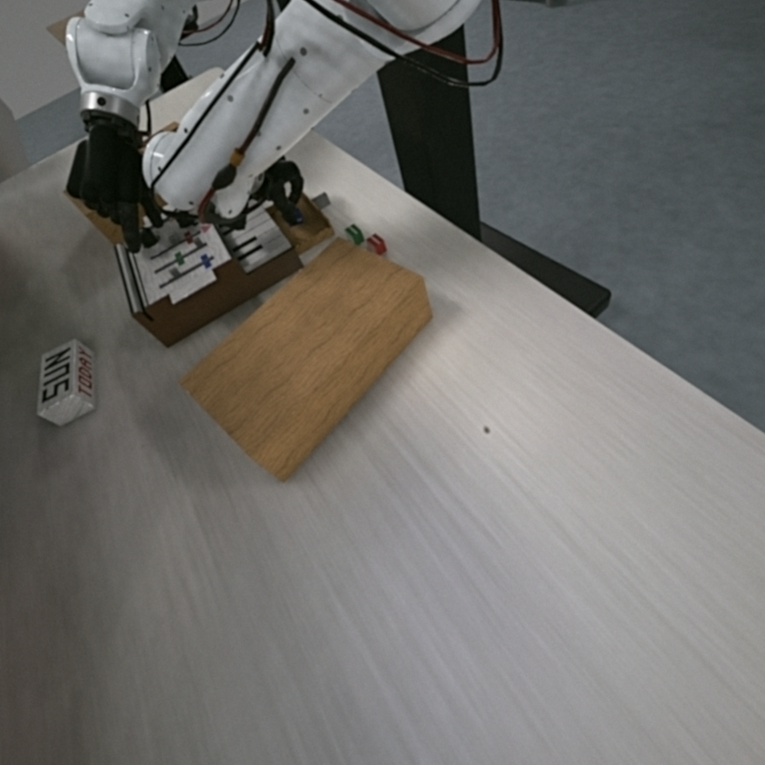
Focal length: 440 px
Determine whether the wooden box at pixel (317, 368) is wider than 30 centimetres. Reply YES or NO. NO
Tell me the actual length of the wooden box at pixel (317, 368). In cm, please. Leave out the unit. 26.6
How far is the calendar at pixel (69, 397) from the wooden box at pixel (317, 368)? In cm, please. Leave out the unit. 37.2
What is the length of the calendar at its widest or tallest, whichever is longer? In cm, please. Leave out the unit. 12.0
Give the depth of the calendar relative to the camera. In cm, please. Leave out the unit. 58.4
